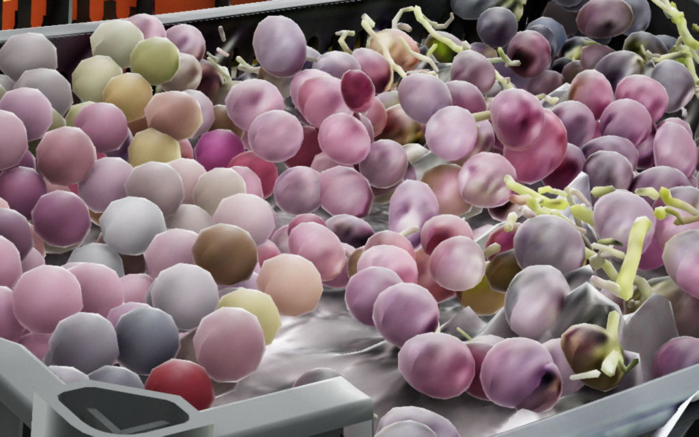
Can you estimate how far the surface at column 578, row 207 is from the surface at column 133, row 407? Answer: 31 cm
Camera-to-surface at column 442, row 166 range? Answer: 72 cm
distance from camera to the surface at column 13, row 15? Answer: 78 cm
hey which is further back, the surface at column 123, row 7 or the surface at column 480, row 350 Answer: The surface at column 123, row 7
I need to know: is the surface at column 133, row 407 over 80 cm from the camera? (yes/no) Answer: No
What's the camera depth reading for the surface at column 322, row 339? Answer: 62 cm
